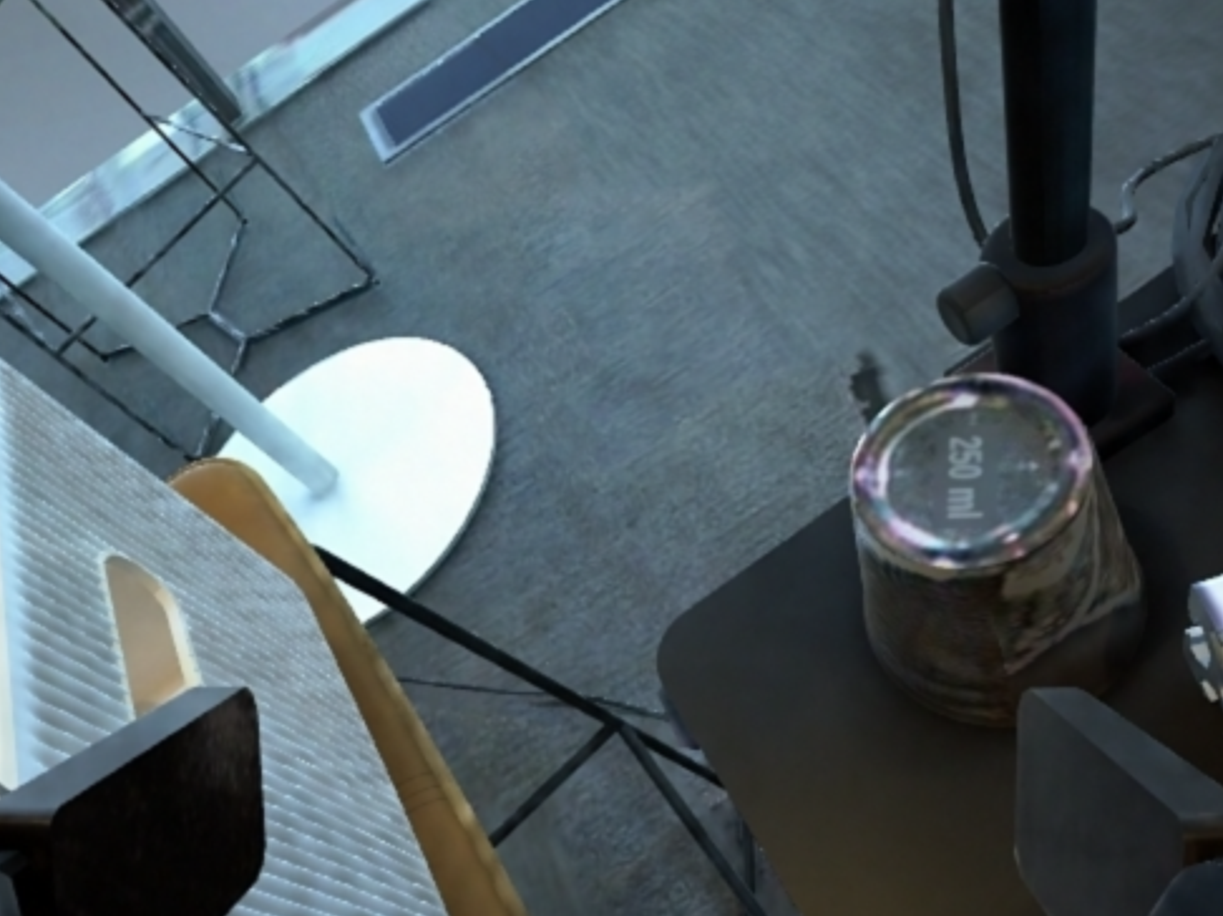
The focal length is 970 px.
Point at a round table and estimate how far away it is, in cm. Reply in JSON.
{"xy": [378, 461], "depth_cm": 155.1}
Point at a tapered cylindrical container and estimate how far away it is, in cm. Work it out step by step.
Location: (995, 597)
Edges: (863, 593), (1112, 503)
Size in the image = sqrt((1112 - 863)^2 + (593 - 503)^2) = 265 px
True size ≈ 6.5 cm
Depth = focal length * true size / size in the image = 970 * 6.5 / 265 = 23.8 cm
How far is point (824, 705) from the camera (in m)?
0.289
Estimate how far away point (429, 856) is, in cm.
34.8
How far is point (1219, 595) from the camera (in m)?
0.215
